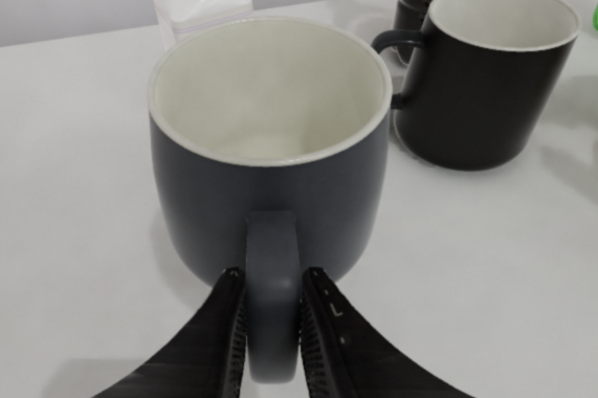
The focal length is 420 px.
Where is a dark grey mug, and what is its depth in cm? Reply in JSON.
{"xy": [263, 96], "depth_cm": 19.2}
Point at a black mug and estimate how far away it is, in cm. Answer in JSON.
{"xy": [487, 115], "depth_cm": 25.5}
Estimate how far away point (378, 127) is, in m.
0.123
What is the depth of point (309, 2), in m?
0.471
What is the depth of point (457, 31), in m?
0.302
